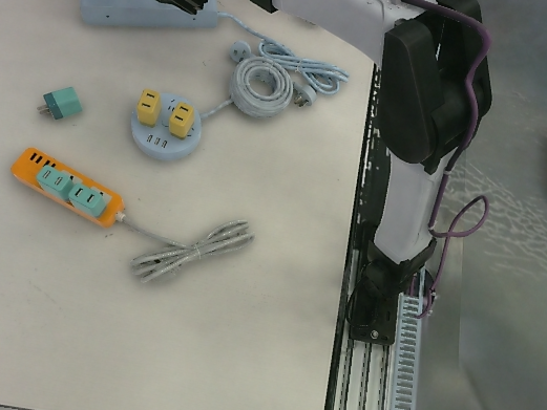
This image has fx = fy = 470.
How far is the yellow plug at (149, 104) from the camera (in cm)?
74.4
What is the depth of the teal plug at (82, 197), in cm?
65.1
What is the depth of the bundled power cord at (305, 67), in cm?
83.8
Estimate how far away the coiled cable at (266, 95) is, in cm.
84.9
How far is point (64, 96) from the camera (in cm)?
72.2
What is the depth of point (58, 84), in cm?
77.0
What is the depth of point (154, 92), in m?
0.72
